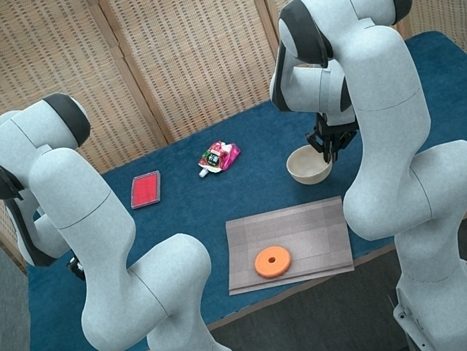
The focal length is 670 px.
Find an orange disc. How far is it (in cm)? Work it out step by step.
Location: (272, 252)
Opposite edges: (255, 267), (290, 256)
Size in the image = sqrt((290 - 255)**2 + (267 - 256)**2) = 37 px
Actual size ~ 8.6 cm
Distance = focal length * actual size / size in the image = 670 * 8.6 / 37 = 155.7 cm
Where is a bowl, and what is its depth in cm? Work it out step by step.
Location: (304, 172)
Opposite edges: (288, 158), (330, 171)
Size in the image = sqrt((330 - 288)**2 + (171 - 158)**2) = 44 px
Actual size ~ 11.7 cm
Distance = focal length * actual size / size in the image = 670 * 11.7 / 44 = 178.2 cm
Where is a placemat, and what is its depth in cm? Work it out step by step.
Location: (313, 235)
Opposite edges: (229, 256), (348, 232)
Size in the image = sqrt((348 - 229)**2 + (256 - 232)**2) = 121 px
Actual size ~ 29.6 cm
Distance = focal length * actual size / size in the image = 670 * 29.6 / 121 = 163.9 cm
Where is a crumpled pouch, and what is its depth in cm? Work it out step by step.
Location: (210, 160)
Opposite edges: (206, 171), (232, 143)
Size in the image = sqrt((232 - 206)**2 + (171 - 143)**2) = 38 px
Actual size ~ 11.1 cm
Distance = focal length * actual size / size in the image = 670 * 11.1 / 38 = 195.7 cm
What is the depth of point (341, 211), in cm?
162.3
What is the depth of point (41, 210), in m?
1.532
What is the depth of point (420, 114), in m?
1.041
